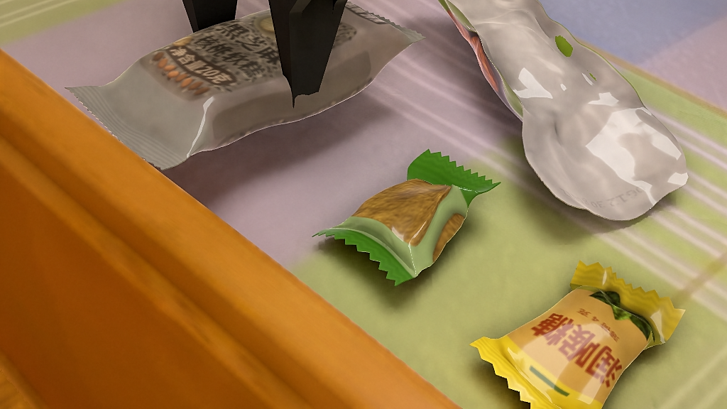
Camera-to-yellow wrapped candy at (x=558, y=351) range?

0.175 metres

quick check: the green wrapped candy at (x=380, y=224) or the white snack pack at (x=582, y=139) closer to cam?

The green wrapped candy

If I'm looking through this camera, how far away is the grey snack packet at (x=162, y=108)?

0.199 metres

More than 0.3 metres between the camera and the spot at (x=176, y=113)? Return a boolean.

False

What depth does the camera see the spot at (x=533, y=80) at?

0.229 metres

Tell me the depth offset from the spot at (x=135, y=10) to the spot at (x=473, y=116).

-0.038 metres

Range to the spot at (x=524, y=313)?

0.196 metres

